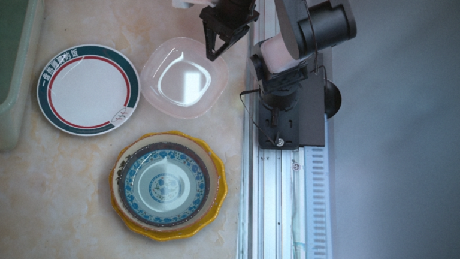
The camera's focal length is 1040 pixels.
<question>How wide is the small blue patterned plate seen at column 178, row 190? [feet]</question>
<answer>0.5</answer>
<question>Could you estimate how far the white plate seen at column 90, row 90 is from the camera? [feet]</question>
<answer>6.0</answer>
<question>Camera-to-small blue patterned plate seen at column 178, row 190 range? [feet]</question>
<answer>5.7</answer>
